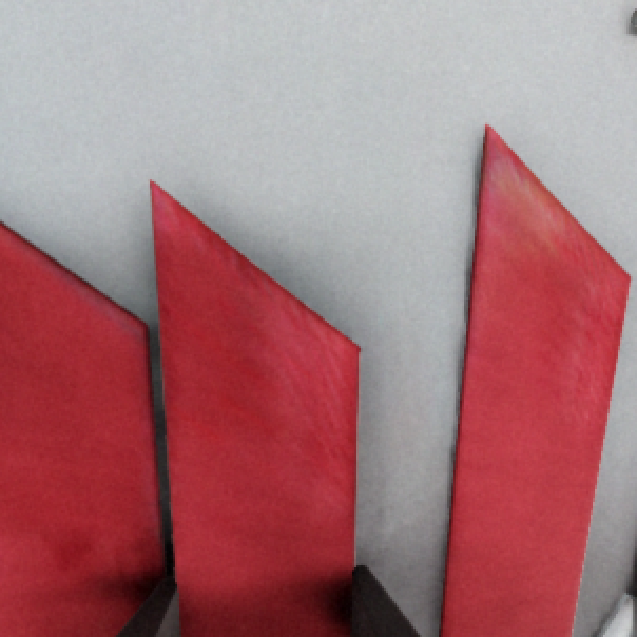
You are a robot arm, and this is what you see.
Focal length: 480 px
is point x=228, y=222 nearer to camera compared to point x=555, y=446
Yes
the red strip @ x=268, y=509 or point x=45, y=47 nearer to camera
Point x=45, y=47
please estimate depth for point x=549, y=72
8.1 centimeters
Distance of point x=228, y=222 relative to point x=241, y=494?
4.8 centimeters
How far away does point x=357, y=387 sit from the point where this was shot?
8.6 centimeters
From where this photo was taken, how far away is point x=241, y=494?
8.9 centimeters
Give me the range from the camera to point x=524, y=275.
9.0 centimeters
